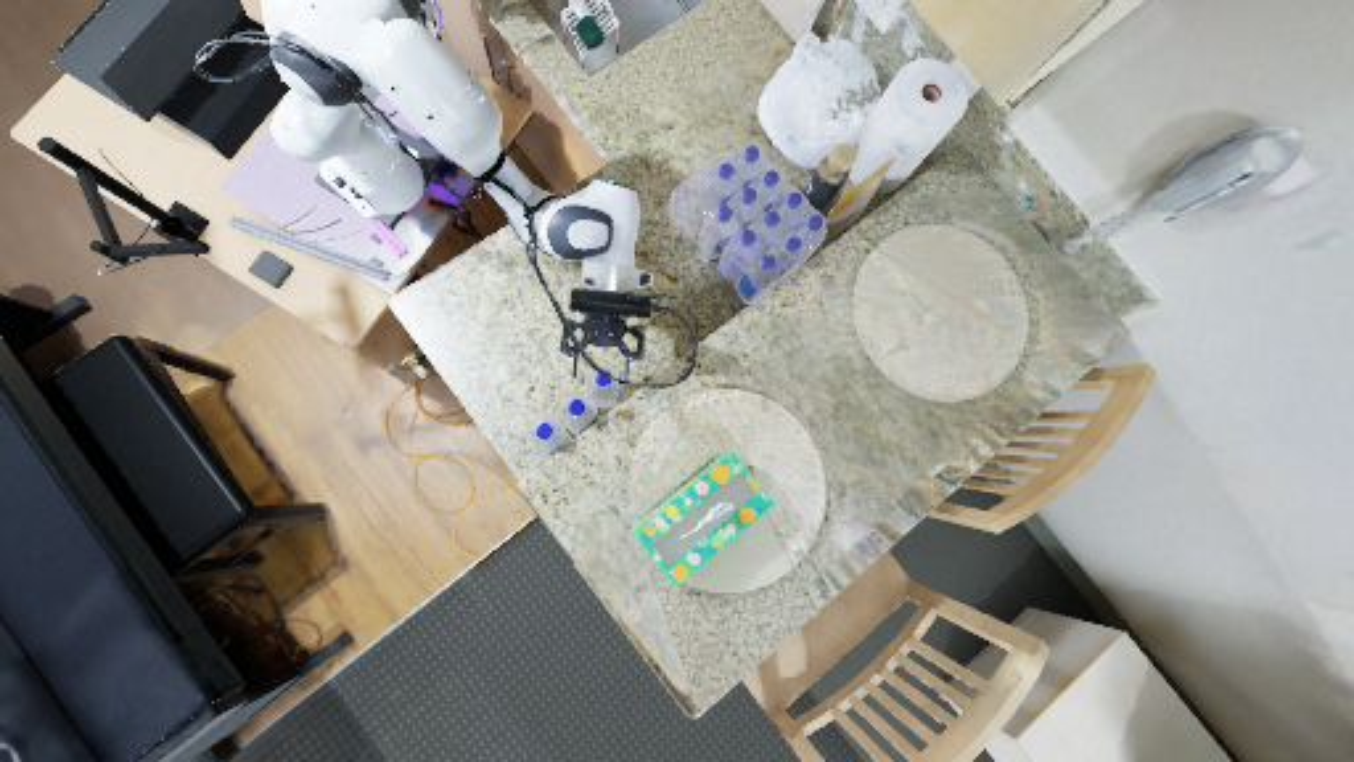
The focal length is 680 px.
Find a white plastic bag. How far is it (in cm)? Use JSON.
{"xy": [842, 93], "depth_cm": 139.4}
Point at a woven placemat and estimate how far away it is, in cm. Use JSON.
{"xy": [932, 284], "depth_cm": 139.5}
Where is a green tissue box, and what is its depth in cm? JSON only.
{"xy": [736, 519], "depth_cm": 118.5}
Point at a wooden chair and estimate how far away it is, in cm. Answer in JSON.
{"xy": [895, 588], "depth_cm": 163.4}
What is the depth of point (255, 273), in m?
1.48
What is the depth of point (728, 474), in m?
1.20
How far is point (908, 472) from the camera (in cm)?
133.0
